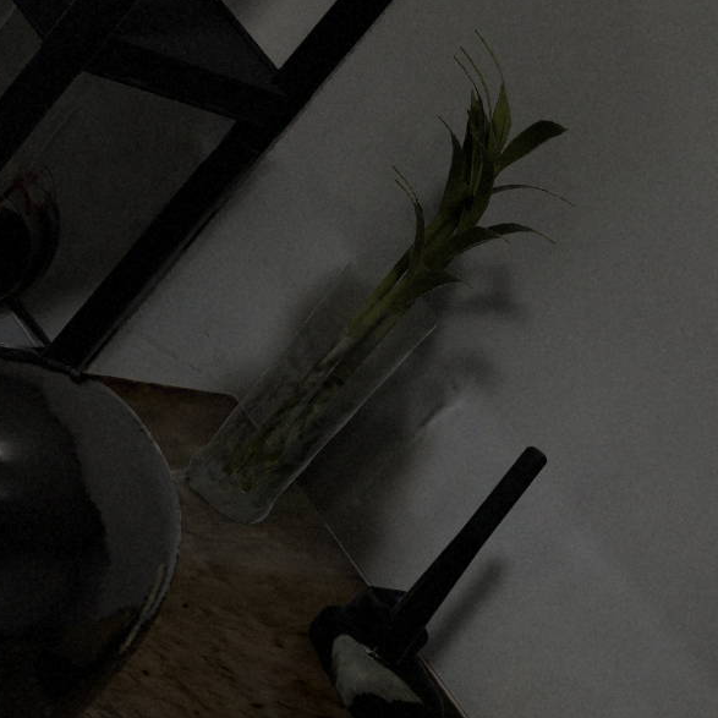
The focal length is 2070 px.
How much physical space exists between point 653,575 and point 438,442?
21.8 centimetres

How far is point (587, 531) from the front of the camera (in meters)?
1.550

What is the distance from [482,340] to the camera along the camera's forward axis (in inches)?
63.92

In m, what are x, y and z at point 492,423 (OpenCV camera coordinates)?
(0.104, 0.051, 1.610)

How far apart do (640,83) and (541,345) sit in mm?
213

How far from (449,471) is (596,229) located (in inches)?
8.80

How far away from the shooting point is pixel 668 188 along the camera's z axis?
1.545 meters

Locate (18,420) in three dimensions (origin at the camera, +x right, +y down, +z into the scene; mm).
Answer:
(-120, 22, 738)

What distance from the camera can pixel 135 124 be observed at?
185.9 cm

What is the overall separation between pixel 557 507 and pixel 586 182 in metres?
0.250

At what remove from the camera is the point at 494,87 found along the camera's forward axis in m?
1.644

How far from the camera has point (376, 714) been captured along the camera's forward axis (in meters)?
1.469

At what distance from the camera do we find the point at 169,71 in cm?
161.3

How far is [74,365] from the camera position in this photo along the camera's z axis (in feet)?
6.007
